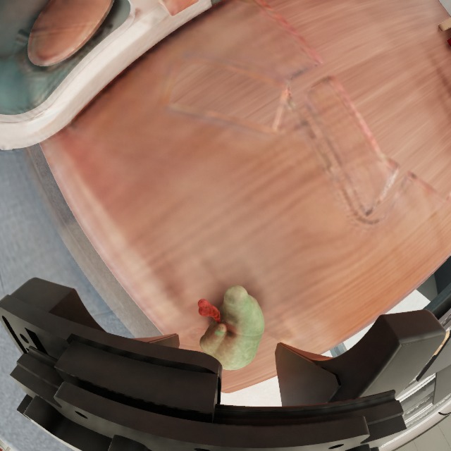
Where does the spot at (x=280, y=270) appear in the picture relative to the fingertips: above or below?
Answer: above
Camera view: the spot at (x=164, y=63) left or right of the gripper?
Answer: left
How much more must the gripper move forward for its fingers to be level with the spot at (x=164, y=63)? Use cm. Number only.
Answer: 4.4
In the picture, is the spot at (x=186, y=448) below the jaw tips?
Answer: yes
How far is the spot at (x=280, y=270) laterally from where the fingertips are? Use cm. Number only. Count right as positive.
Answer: +3.4
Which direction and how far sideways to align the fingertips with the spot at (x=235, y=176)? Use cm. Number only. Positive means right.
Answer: +0.2
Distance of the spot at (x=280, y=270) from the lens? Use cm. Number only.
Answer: 15.2
